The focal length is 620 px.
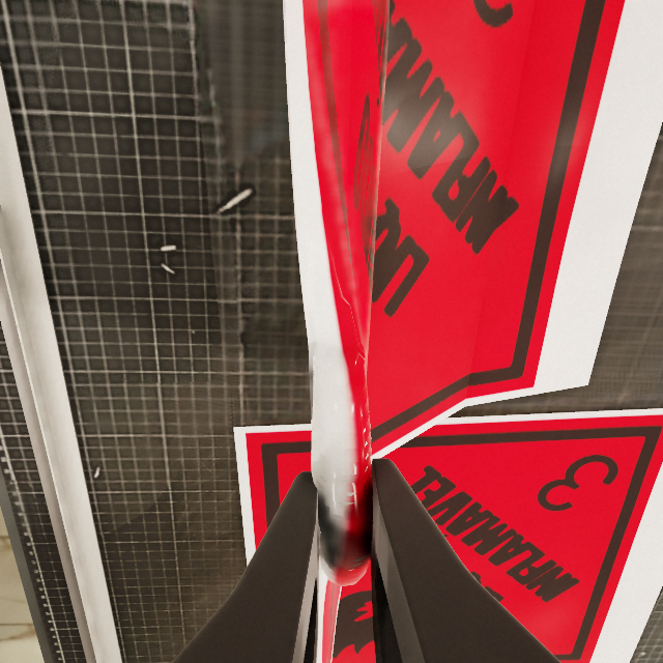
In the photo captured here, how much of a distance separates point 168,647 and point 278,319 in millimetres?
330

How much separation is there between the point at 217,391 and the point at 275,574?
0.33 meters

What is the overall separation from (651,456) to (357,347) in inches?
16.60

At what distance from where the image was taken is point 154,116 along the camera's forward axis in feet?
0.99

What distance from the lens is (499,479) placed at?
0.44 m

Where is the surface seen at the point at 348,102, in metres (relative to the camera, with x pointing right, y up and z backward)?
(0.004, 0.057, -0.155)

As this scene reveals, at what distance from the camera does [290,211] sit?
0.33m

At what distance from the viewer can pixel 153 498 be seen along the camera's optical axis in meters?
0.43

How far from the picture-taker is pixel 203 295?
1.159 feet

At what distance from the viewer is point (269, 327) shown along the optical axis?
0.37 metres

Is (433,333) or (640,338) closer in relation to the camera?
(433,333)

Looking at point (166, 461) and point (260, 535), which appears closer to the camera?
point (166, 461)

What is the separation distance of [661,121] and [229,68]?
8.54 inches

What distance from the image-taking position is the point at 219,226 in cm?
33.3

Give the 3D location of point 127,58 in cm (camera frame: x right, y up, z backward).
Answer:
(-9.4, 12.6, -28.7)

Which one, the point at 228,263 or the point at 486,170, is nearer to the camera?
the point at 486,170

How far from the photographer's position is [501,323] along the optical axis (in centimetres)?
35.8
